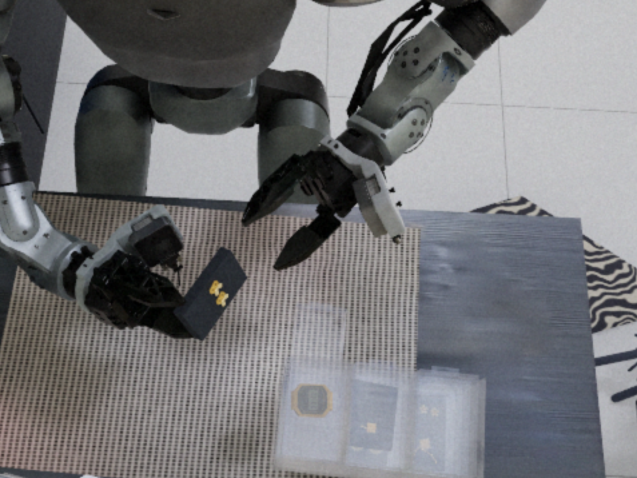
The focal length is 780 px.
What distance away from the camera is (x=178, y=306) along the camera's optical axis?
0.670 meters

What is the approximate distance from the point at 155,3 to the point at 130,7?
2.2 cm

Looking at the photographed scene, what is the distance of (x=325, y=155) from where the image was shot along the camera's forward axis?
28.28 inches

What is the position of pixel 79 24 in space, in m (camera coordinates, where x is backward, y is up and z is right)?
(-0.672, 0.186, -0.207)

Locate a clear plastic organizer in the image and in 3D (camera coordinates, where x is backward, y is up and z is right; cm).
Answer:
[363, 430], at (-69.5, -16.9, 4.0)

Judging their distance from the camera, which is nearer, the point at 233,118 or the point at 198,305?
the point at 198,305

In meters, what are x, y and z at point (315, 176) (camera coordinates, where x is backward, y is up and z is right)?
(-0.703, 0.056, -0.002)

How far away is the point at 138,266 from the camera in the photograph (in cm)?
71.9

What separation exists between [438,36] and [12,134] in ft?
1.357

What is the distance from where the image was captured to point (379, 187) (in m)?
0.677

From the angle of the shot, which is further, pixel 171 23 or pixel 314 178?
pixel 314 178

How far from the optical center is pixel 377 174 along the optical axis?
68.6 cm

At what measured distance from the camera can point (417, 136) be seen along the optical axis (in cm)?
74.5

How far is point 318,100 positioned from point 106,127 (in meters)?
0.268

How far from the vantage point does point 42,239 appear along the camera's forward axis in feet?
2.462

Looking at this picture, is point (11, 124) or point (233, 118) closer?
point (11, 124)

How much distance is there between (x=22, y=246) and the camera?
74.0 centimetres

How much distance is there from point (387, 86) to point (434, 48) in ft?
0.180
